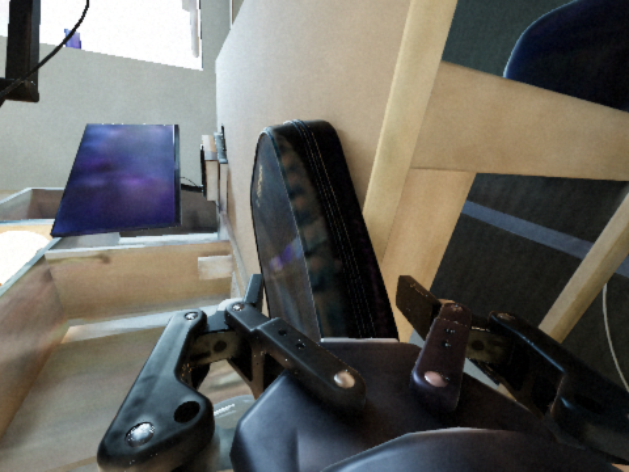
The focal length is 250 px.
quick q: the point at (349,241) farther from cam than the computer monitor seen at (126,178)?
no
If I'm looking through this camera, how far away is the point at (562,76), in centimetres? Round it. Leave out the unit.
48
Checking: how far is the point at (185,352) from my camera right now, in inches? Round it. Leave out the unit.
3
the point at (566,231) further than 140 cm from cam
no
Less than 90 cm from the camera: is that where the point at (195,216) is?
no
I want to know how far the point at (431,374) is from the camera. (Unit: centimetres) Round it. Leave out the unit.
7
